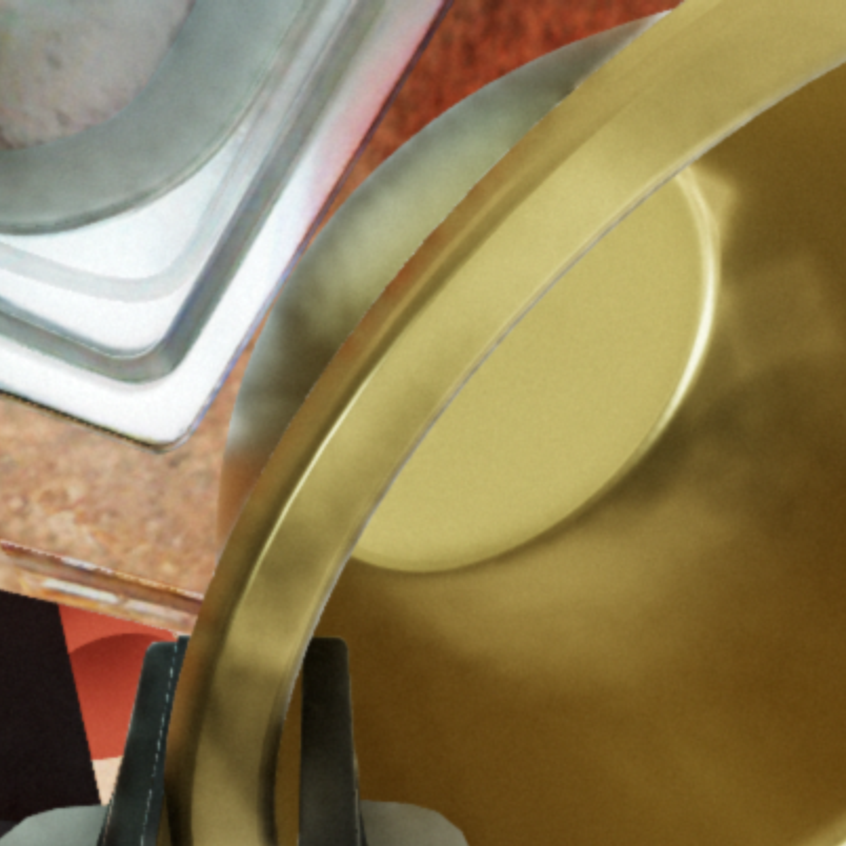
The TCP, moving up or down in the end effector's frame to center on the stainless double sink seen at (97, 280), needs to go 0.019 metres down.
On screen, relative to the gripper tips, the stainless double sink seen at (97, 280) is higher.
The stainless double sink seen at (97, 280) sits 0.249 metres from the gripper's fingertips.
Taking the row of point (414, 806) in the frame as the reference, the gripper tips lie above it.
